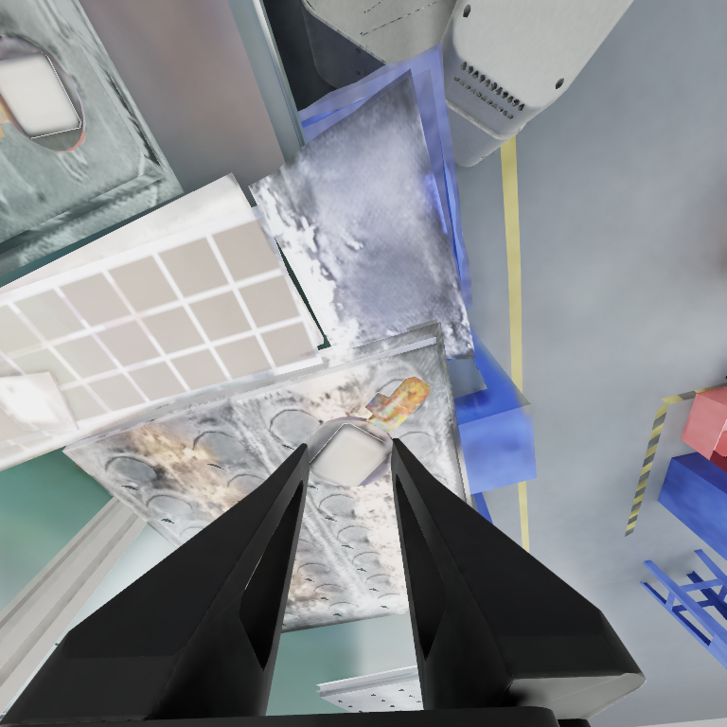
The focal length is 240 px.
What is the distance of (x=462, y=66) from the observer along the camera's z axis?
1.303 ft

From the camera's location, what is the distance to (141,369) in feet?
0.52

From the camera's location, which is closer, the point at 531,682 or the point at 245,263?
the point at 531,682

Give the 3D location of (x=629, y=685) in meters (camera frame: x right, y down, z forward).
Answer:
(0.037, 0.045, 0.033)

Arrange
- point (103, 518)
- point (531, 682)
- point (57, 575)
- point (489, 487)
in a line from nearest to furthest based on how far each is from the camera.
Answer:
point (531, 682), point (57, 575), point (103, 518), point (489, 487)

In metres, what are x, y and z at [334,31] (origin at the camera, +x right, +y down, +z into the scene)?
(-0.053, -0.614, 0.437)

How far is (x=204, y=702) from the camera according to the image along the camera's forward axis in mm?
39

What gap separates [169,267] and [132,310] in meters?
0.04

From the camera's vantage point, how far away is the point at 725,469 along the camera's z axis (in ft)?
3.51

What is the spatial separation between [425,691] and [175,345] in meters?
0.19

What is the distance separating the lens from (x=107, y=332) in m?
0.15

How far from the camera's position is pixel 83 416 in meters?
0.17

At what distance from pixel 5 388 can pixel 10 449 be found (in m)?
0.07

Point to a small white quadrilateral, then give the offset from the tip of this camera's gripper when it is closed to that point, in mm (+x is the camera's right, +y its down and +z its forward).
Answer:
[25, 405], offset (-233, -11, 57)

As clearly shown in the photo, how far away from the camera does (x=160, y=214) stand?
0.404 feet

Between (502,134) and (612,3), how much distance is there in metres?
0.19

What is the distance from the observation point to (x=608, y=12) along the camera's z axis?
0.33 metres

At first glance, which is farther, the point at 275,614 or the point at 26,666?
the point at 26,666
